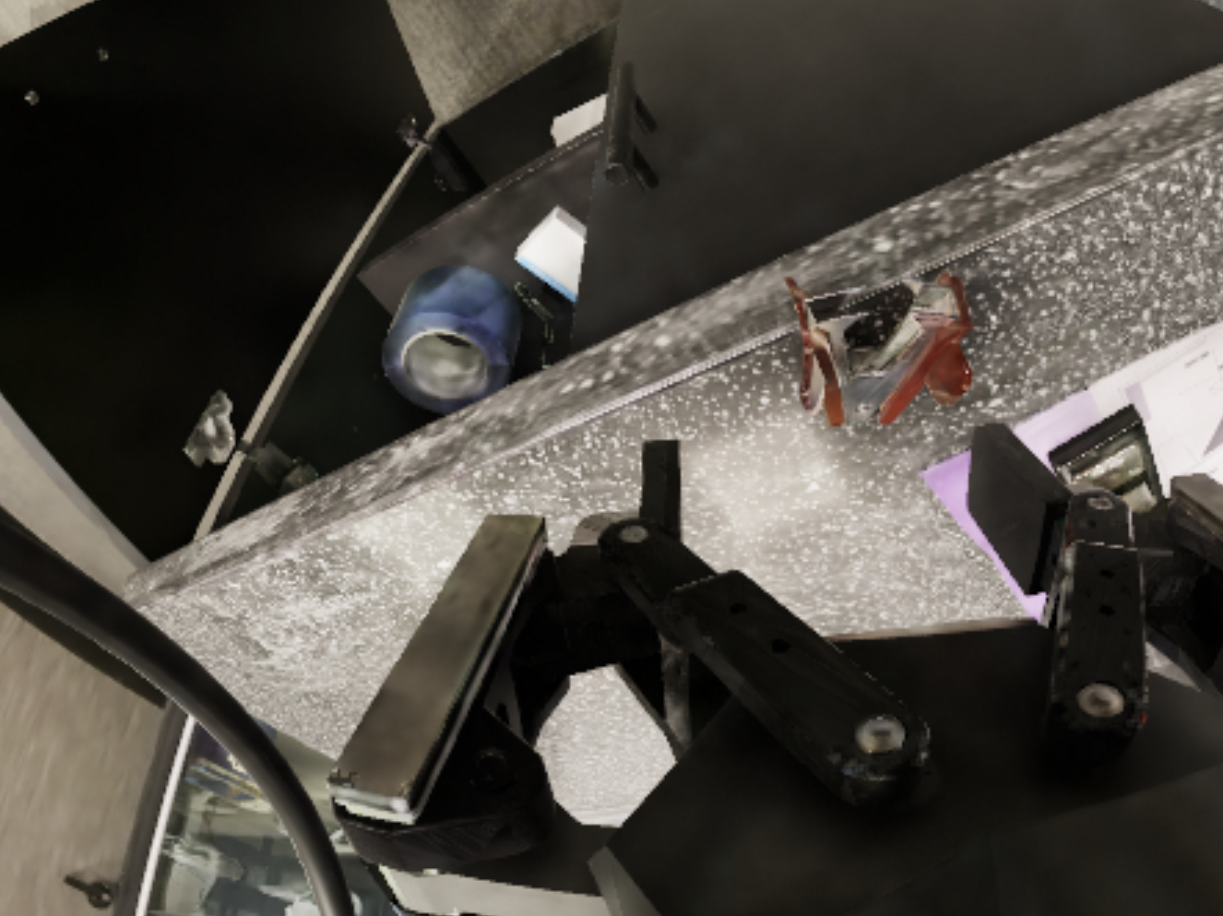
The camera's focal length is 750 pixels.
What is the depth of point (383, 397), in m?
0.614
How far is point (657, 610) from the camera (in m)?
0.098
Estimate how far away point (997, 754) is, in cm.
7.0
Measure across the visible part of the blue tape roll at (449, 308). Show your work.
Physical size ≈ 13.0 cm
Edge pixels: (431, 408), (478, 268)
Size in the image = √((478 − 431)² + (408 − 268)²) = 148 px
